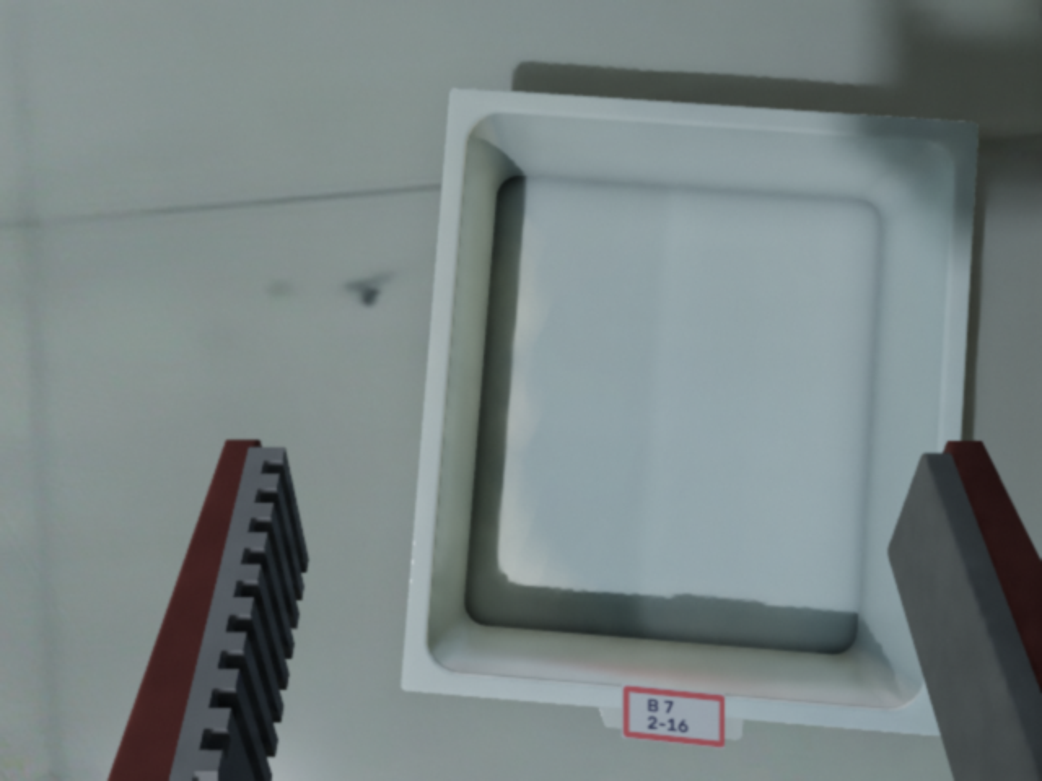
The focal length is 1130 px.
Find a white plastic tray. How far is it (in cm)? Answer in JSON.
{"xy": [697, 472], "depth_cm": 61.7}
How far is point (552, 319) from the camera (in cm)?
62.5
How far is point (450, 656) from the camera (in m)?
0.551
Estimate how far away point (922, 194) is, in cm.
57.4
